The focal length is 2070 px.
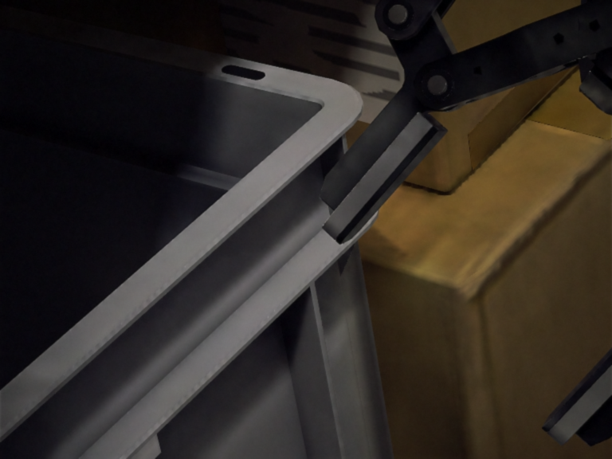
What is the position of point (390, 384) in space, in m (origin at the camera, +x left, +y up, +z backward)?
(-0.036, -0.065, -0.871)

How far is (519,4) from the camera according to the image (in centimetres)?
87.0

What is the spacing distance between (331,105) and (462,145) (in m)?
0.17

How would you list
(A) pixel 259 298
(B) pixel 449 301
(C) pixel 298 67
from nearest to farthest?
(A) pixel 259 298
(B) pixel 449 301
(C) pixel 298 67

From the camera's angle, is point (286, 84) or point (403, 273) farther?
point (403, 273)

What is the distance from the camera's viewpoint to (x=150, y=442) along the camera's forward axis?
2.091ft

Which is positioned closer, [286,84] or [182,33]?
[286,84]

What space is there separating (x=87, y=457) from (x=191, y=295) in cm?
6.4

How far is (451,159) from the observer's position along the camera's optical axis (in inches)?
33.66

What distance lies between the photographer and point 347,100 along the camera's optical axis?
2.291 ft

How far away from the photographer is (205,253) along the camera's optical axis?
63.8 centimetres

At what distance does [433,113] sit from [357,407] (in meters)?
0.14

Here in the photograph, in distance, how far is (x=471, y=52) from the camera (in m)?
0.49

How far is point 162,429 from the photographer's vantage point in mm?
670

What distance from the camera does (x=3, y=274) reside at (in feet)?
2.84

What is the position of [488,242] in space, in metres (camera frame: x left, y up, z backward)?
(-0.073, -0.005, -0.830)

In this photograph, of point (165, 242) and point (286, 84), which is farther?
point (165, 242)

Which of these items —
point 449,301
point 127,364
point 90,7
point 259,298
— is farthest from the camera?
point 90,7

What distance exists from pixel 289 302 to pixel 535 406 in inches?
9.08

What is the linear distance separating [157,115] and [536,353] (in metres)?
0.21

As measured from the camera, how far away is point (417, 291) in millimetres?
827

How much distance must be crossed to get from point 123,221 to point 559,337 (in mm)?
204

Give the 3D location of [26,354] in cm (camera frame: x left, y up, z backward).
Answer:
(12.0, -5.4, -89.0)
